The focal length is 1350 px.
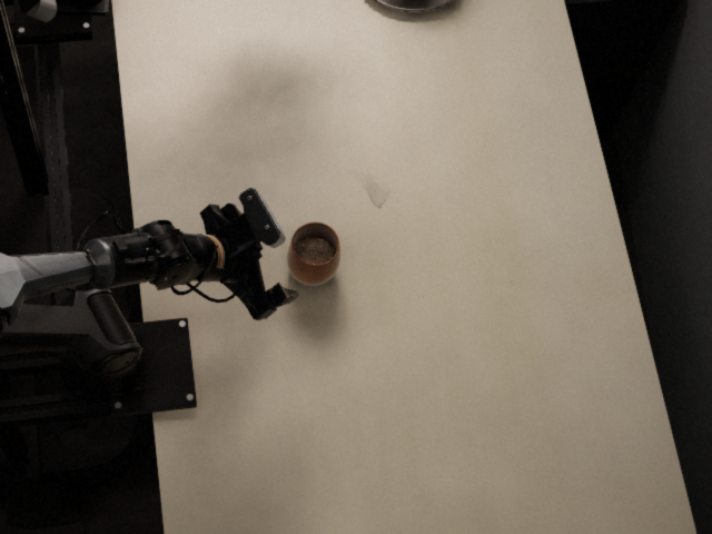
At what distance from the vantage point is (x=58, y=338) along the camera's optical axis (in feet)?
5.139

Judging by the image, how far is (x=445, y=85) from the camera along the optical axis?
6.658 ft

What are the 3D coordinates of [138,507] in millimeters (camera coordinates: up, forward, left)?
(-443, 2488, 400)

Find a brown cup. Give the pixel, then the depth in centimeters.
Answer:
(307,254), 186.5 centimeters

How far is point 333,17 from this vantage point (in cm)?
205.8

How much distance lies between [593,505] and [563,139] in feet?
1.807

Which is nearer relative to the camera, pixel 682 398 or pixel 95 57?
pixel 682 398

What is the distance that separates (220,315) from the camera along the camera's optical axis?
1.852 meters

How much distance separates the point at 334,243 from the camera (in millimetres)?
1860

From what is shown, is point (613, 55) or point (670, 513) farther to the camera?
point (613, 55)

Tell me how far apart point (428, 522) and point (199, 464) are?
30.9 centimetres

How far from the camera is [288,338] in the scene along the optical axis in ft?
6.063

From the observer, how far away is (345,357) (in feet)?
6.053

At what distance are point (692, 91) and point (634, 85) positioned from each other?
275 mm

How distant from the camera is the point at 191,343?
1.833 meters

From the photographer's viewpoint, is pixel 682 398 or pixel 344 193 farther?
pixel 682 398

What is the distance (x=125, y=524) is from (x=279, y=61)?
95.3 centimetres

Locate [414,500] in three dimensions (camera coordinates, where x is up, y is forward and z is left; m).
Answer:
(-0.306, 1.776, -0.077)
